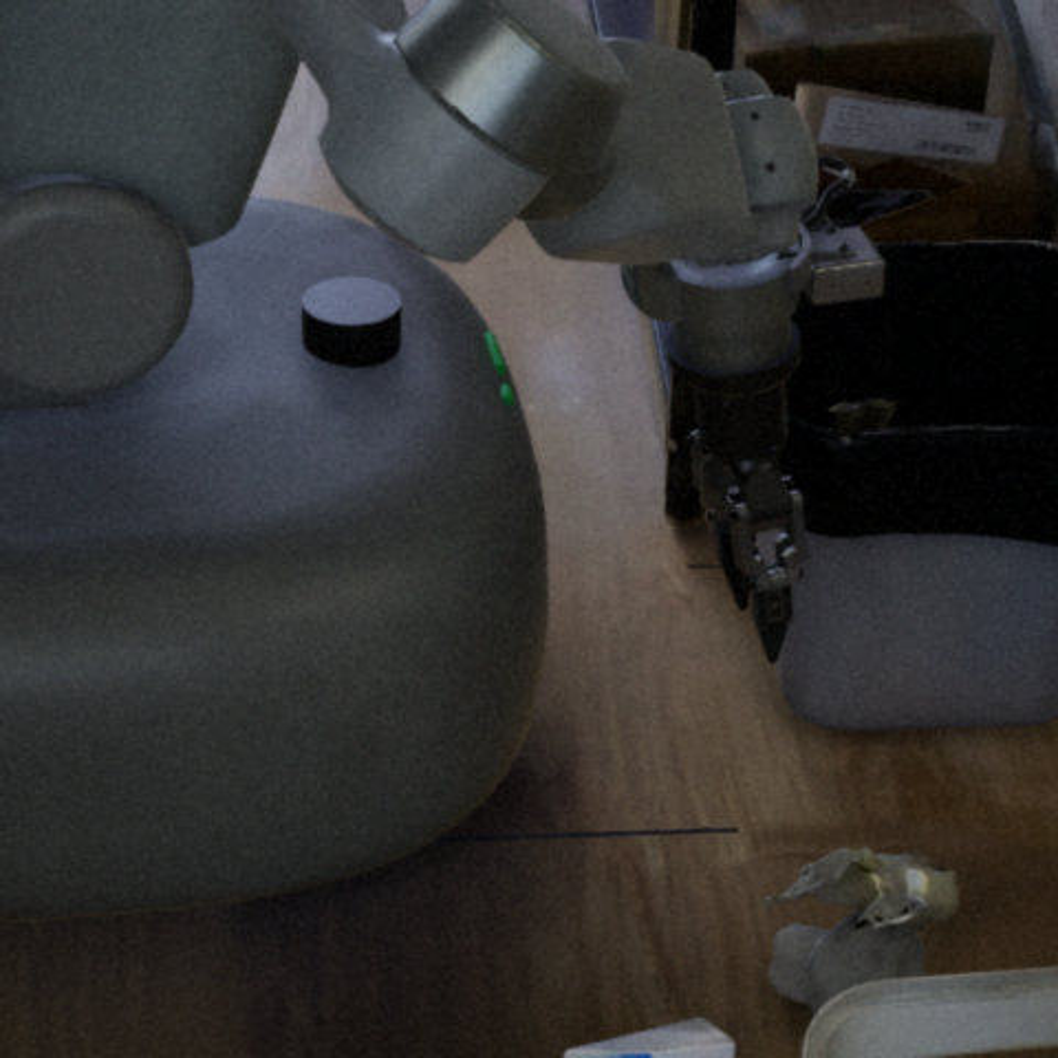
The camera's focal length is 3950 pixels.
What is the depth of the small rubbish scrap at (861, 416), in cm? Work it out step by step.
Physical size ≈ 4.2 cm
Opposite edges: (831, 421), (894, 411)
Size in pixels = sqrt((894 - 831)^2 + (421 - 411)^2) = 64 px
Depth = focal length * physical size / size in pixels = 3950 * 4.2 / 64 = 259.2 cm
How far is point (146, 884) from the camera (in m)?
2.24
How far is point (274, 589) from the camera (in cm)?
219.8
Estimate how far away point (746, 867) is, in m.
2.42
